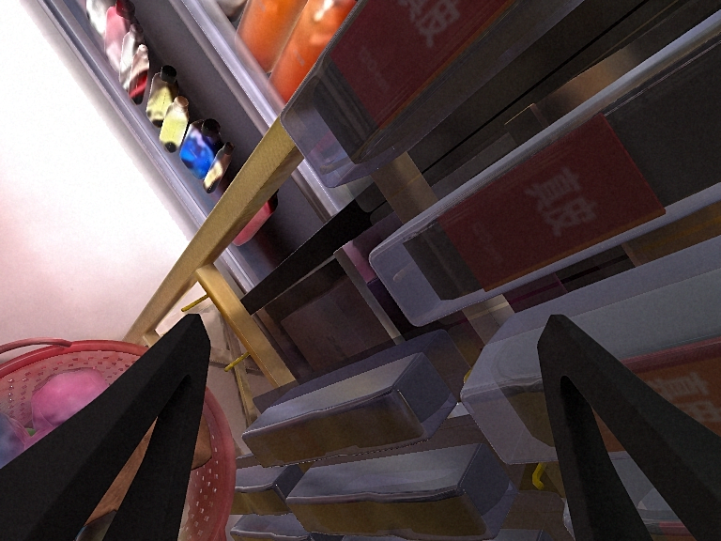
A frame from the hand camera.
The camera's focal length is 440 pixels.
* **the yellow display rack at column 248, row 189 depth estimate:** 37.4 cm
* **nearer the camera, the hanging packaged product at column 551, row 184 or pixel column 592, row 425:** Pixel column 592, row 425
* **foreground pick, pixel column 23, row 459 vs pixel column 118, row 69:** Pixel column 23, row 459
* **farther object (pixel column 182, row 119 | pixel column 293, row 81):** Pixel column 182, row 119
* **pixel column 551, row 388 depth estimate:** 11.2 cm
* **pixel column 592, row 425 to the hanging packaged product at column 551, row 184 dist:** 8.5 cm
